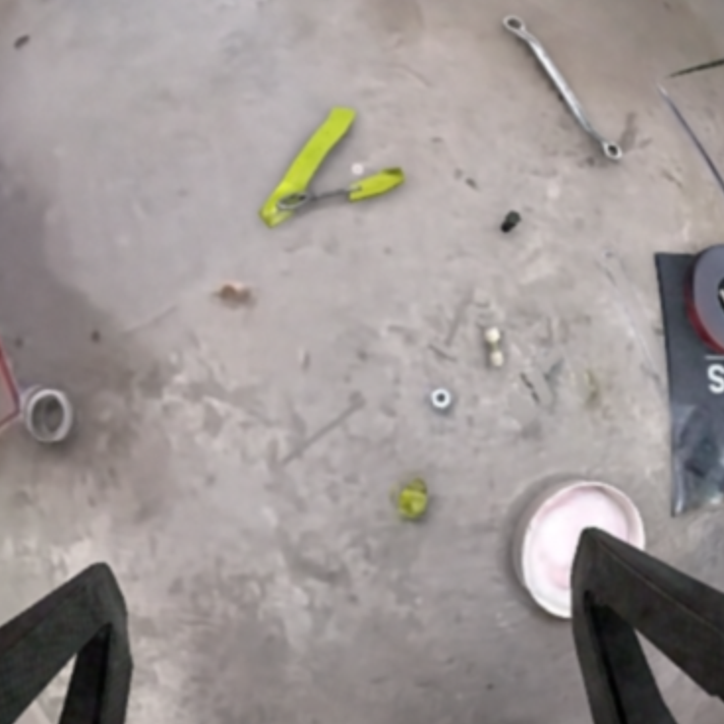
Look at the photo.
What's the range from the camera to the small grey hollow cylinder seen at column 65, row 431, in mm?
Along the camera's viewing axis, the small grey hollow cylinder seen at column 65, row 431 is 376 mm out.
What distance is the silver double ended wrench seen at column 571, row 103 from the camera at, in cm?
The z-distance from the camera to the silver double ended wrench seen at column 571, row 103 is 42.6 cm.
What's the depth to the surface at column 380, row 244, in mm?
The depth of the surface at column 380, row 244 is 412 mm.
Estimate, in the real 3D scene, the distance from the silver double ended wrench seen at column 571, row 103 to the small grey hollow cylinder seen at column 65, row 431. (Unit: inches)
The 3D distance between the silver double ended wrench seen at column 571, row 103 and the small grey hollow cylinder seen at column 65, row 431 comes to 19.8 in.
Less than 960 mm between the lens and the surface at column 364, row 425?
Yes.
